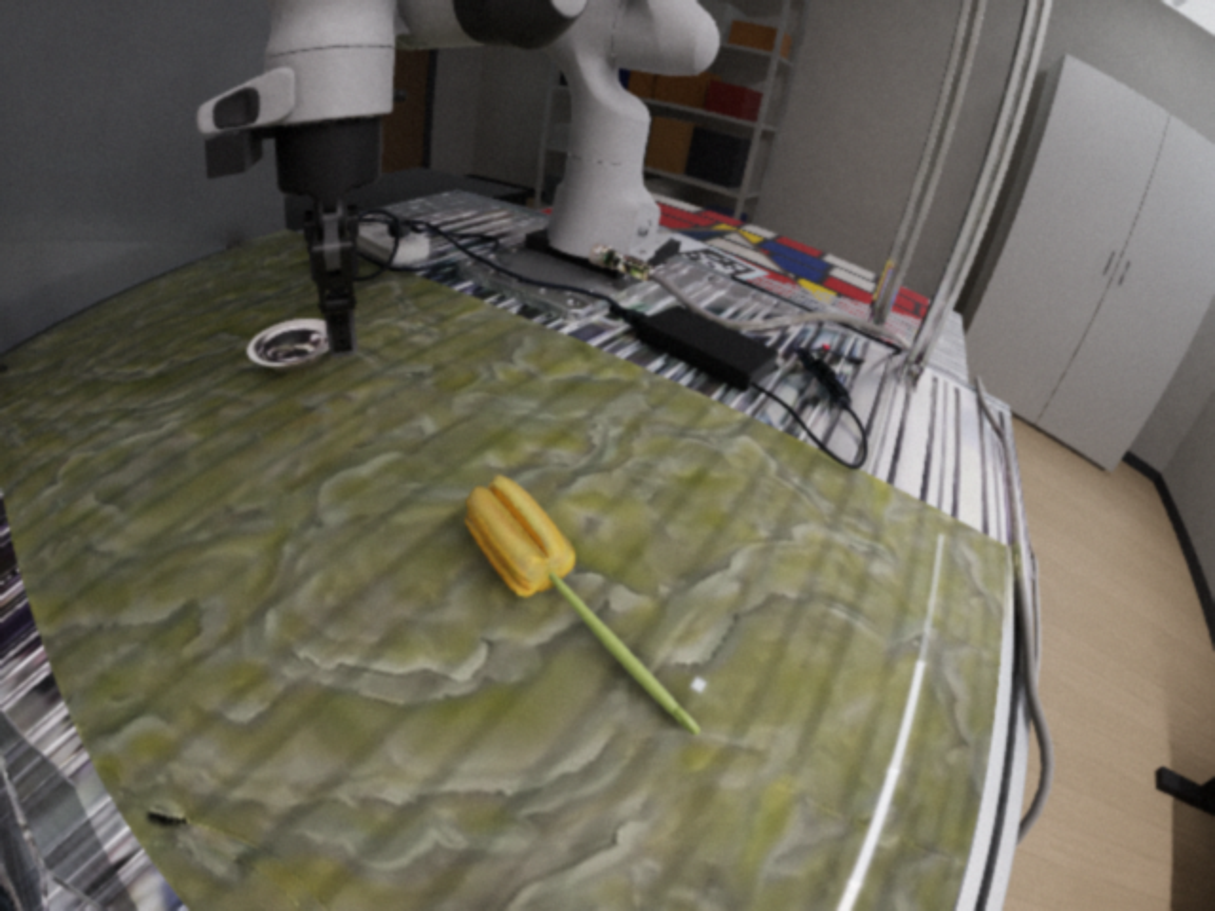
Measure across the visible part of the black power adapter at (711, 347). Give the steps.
Real span ~ 17.9 cm
Opposite edges: (635, 309), (766, 375)
Span in the image = sqrt((766 - 635)**2 + (375 - 309)**2) = 147 px
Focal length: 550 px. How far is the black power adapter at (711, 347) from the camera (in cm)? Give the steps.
Distance from the camera = focal length * real span / span in the image = 550 * 17.9 / 147 = 67.0 cm
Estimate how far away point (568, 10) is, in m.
0.26
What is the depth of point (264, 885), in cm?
17.2
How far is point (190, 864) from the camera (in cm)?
16.5
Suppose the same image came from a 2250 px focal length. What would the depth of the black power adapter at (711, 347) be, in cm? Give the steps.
Distance from the camera = focal length * real span / span in the image = 2250 * 17.9 / 147 = 274.0 cm
